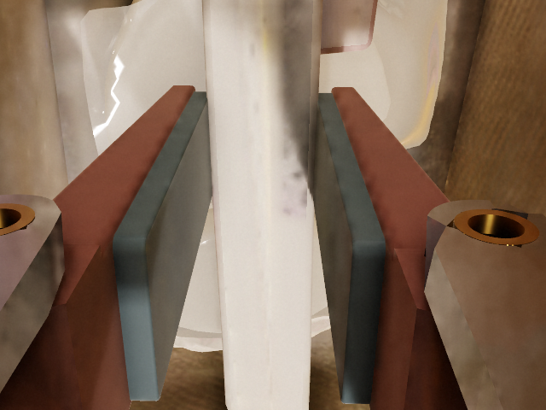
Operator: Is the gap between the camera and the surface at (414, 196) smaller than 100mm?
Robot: yes
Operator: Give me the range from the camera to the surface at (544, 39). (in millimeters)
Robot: 128
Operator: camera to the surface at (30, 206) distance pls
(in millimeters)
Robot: 46
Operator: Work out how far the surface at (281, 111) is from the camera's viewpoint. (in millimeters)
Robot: 102
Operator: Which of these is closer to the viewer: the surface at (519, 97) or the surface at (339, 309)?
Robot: surface at (339, 309)
